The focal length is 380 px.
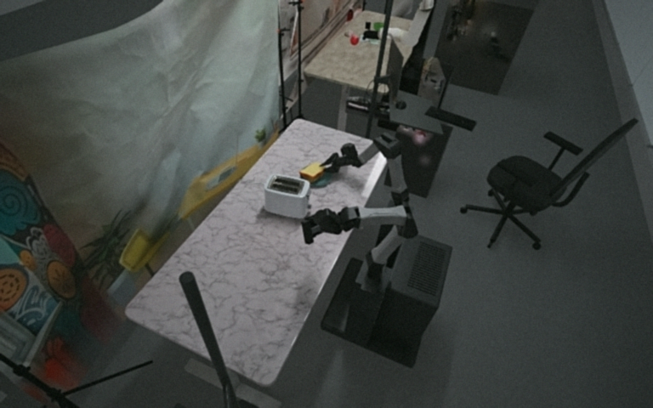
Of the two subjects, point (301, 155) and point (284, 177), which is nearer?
point (284, 177)

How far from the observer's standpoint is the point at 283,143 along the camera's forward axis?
2.394 metres

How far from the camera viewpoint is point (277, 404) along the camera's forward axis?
1998 millimetres

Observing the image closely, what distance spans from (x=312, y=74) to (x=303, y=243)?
5.718ft

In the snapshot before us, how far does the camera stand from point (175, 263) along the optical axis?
1.732 meters

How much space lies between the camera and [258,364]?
4.735 ft

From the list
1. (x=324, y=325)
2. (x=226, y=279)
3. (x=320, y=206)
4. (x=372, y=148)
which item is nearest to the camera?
(x=226, y=279)

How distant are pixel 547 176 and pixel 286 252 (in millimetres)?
2069

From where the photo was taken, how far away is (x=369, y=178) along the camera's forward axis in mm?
2217

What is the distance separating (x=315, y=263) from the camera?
5.839ft

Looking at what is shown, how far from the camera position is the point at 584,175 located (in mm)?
2360

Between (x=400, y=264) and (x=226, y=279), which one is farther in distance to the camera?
(x=400, y=264)

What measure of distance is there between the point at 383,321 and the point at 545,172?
1720mm

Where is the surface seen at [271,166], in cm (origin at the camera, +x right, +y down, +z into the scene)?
(-32.6, -22.5, 223.6)

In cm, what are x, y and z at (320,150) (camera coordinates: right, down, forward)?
(-4.0, -34.0, 236.9)

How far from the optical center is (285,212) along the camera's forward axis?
6.321 feet

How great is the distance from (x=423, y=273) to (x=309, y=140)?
1.103 meters
